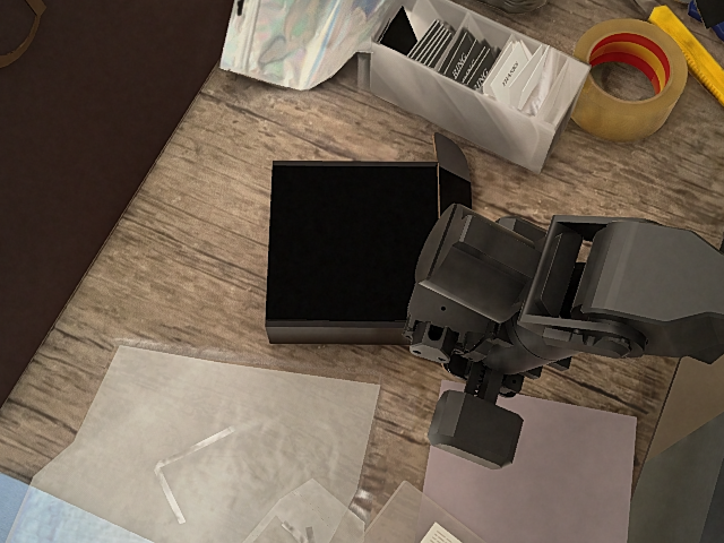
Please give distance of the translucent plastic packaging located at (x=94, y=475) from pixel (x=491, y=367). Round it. 35 centimetres
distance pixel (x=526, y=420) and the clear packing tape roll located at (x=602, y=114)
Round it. 30 centimetres
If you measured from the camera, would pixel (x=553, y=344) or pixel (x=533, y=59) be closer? pixel (x=553, y=344)
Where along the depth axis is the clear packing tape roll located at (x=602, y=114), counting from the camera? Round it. 93 centimetres
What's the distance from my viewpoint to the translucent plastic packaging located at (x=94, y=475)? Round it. 82 centimetres
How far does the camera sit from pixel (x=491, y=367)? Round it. 71 centimetres
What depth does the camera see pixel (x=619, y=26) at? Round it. 95 centimetres
